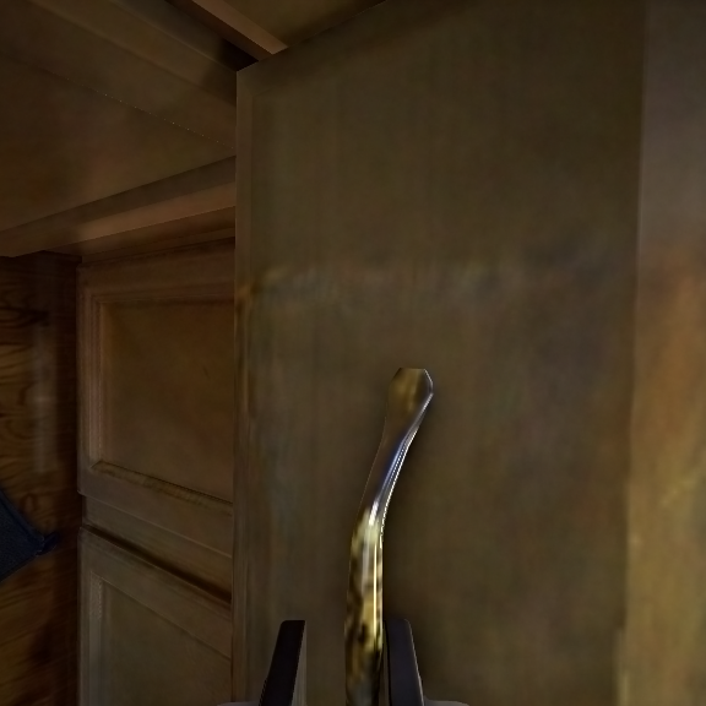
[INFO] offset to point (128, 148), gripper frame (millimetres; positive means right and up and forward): (-132, +200, +159)
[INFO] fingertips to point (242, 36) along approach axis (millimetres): 65
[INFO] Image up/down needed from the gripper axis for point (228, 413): up
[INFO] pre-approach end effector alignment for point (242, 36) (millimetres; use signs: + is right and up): (-43, +206)
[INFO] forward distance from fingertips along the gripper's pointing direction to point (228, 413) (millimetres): 378
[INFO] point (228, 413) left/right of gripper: left
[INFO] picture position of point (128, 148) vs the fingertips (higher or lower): higher
